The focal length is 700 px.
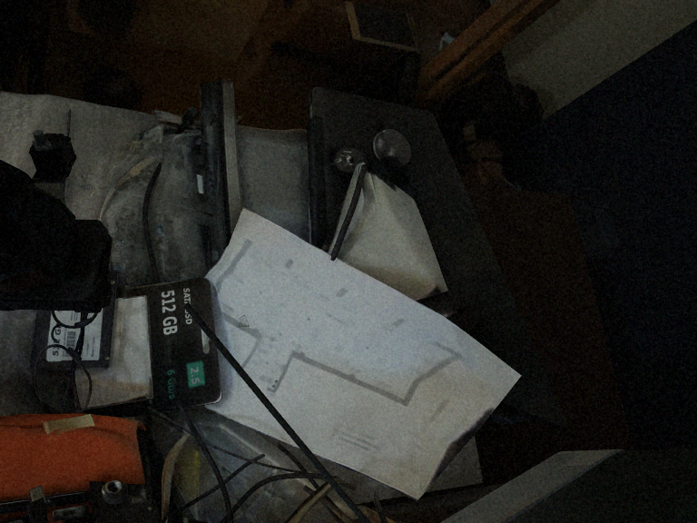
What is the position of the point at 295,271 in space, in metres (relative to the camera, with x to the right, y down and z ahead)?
(-0.056, 0.011, 0.733)

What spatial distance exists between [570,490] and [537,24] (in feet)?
5.38

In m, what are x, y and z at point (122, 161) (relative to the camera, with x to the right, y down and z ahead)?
(-0.244, -0.108, 0.748)

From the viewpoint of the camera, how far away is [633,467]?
528 millimetres

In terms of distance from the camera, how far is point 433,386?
2.257ft

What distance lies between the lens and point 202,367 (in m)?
0.67

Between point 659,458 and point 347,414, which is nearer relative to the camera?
point 659,458

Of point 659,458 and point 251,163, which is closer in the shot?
point 659,458

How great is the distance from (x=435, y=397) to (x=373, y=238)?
208 mm

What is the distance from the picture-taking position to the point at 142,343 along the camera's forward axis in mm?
670

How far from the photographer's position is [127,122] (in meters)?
0.78

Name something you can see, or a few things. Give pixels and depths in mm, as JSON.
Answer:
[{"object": "white paper", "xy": [379, 349], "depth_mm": 708}, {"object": "dark grey bar", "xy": [218, 113], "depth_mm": 788}, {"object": "small beige tape strip", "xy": [69, 423], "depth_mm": 563}, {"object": "black cable", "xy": [156, 274], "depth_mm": 701}]

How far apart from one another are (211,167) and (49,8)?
63.1 cm

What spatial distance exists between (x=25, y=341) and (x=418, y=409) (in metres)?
0.38

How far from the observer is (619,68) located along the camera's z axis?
1669mm

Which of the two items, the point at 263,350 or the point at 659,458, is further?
the point at 263,350

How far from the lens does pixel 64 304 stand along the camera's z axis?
0.54m

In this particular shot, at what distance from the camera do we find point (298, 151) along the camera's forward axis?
2.790 feet
